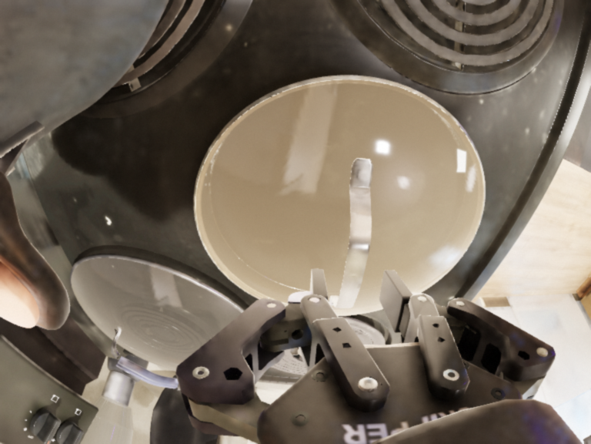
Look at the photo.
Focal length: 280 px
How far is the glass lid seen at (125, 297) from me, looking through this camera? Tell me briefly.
About 274 millimeters from the camera.
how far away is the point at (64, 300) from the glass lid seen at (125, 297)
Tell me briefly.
Approximately 242 millimeters.
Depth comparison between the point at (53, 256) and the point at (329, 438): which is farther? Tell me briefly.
The point at (53, 256), it's more distant.
